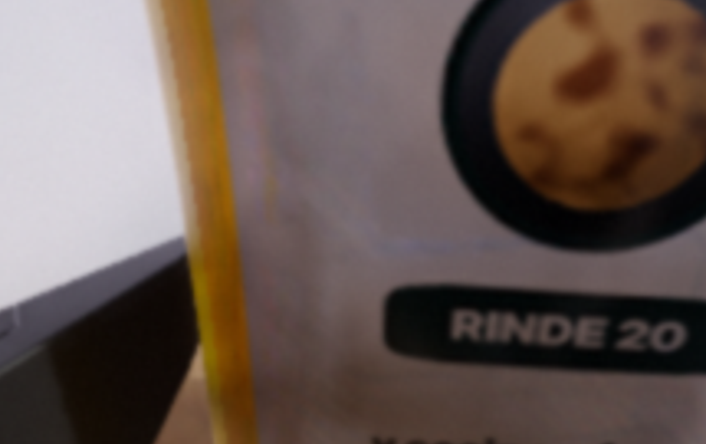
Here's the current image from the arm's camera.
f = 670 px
Not the pixel distance, the real one: how far is the spot at pixel (359, 314) from the spot at pixel (497, 1) in inches?
=> roughly 1.3 inches
How far does the spot at pixel (412, 97) lie from the point of view of this shot in inches?
=> roughly 2.1 inches
how far is the spot at pixel (510, 307) from the spot at pixel (372, 416) in real life
(in inches)
=> roughly 0.8 inches
What's the z-distance of the spot at pixel (372, 416) from the camera in inches?
=> roughly 2.8 inches
What's the depth to the spot at pixel (612, 284) in inches?
=> roughly 2.4 inches
What's the distance to the spot at pixel (497, 1) from the camera position in inches?
=> roughly 1.9 inches
